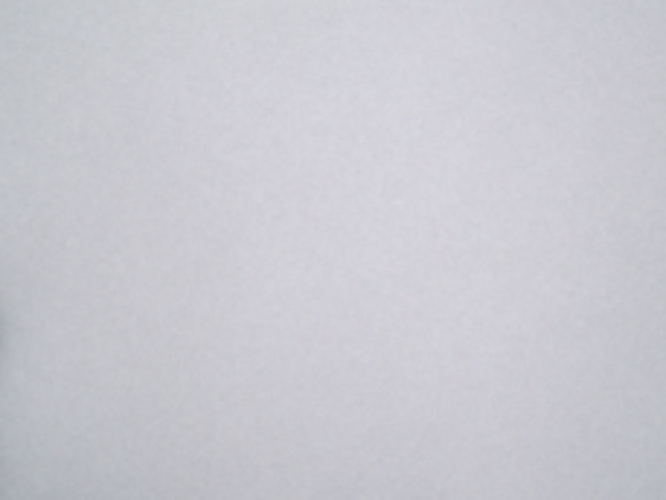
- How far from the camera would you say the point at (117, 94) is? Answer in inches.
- ~6.1 in
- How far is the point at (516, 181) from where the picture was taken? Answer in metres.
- ~0.152 m
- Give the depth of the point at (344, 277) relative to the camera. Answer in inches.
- ~5.9 in
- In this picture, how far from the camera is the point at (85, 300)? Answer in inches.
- ~5.9 in
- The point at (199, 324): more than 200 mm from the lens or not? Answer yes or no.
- no
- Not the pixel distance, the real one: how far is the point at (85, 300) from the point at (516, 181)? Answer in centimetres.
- ~5.3 cm
